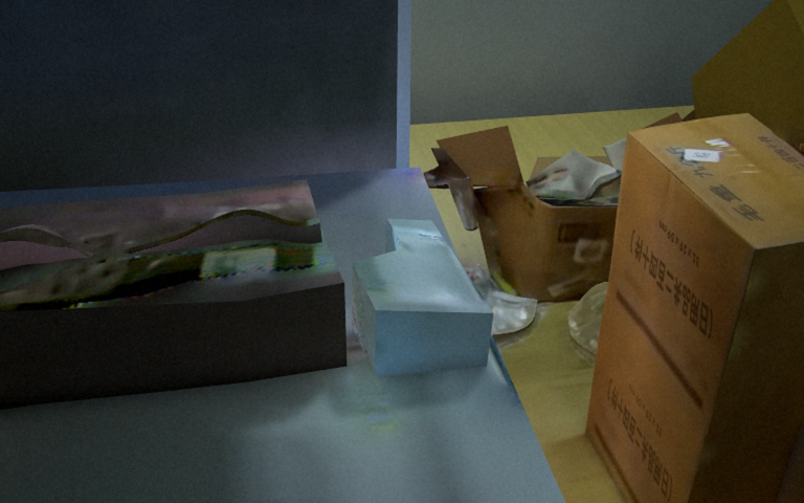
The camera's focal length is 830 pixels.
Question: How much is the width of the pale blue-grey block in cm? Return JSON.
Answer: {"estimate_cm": 7.3}

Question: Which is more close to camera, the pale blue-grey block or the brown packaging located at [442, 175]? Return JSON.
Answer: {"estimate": "pale blue-grey block"}

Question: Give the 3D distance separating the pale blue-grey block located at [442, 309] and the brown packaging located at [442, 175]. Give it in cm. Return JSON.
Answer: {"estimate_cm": 125.5}

